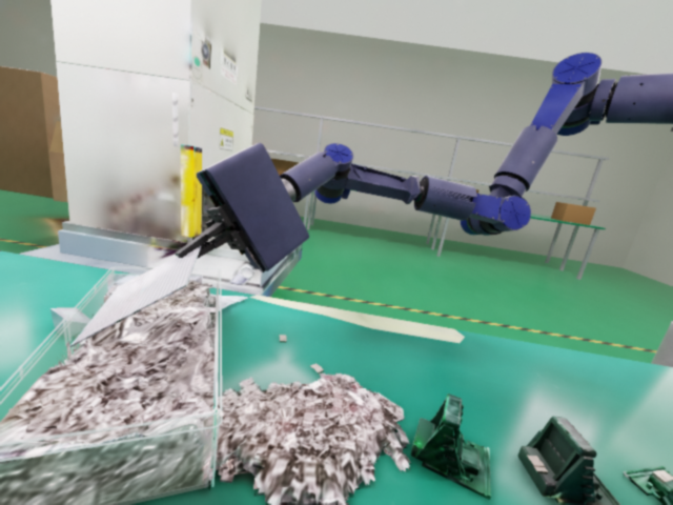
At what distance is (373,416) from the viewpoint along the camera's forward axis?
325 mm

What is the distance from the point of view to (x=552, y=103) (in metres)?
0.65

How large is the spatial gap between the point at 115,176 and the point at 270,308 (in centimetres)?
46.1

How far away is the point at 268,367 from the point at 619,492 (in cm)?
38.2

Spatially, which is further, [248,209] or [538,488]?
[248,209]

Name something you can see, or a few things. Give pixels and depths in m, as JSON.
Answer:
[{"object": "black l-shaped component", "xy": [554, 452], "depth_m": 0.295}, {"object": "yellow light curtain bar", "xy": [187, 227], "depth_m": 0.643}]

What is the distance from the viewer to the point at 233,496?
0.792ft

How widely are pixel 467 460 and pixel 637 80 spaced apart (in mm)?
806

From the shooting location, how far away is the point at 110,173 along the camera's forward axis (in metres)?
0.66

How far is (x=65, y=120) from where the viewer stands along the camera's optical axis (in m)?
0.64

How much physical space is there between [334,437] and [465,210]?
425mm

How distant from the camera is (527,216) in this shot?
572mm

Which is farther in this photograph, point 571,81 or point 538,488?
point 571,81

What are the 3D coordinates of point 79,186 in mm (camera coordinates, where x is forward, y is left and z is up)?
(675, 566, 145)

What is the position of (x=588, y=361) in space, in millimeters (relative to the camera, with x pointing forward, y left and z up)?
(535, -439, -190)

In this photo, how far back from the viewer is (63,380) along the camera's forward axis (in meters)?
0.26

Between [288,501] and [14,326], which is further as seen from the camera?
[14,326]

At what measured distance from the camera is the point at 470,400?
391 mm
